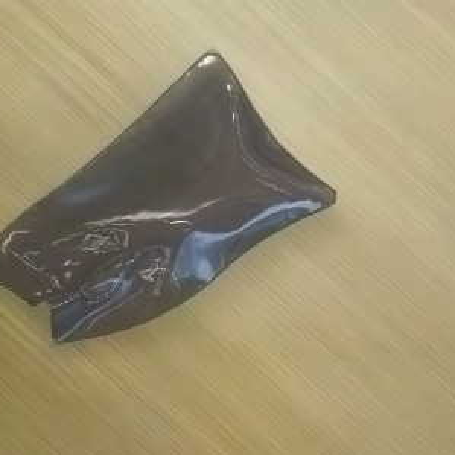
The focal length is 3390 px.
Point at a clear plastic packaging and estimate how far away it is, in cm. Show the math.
Position in the image: (96, 238)
Edges: (50, 314), (269, 129)
Size in pixels = √((269 - 50)² + (314 - 129)²) = 287 px
True size ≈ 16.2 cm
Distance = focal length · true size / size in pixels = 3390 · 16.2 / 287 = 191.4 cm
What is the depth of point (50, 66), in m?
1.958
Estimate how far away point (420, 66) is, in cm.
195.6
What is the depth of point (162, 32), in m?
1.960
